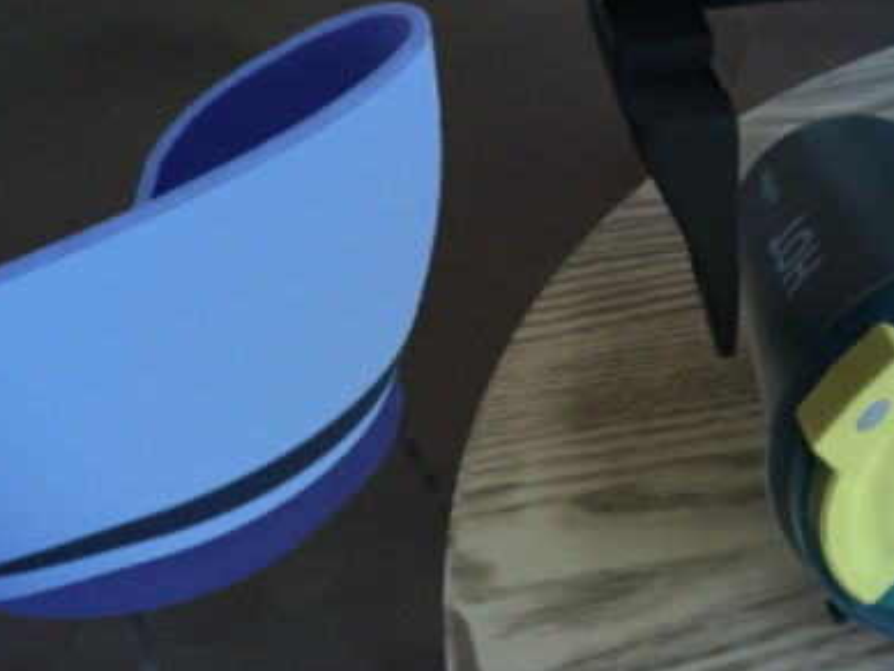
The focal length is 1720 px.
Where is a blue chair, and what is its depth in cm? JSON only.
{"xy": [74, 423], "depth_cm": 118.1}
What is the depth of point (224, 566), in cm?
137.7
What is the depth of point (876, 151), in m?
0.417
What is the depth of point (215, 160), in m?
1.706
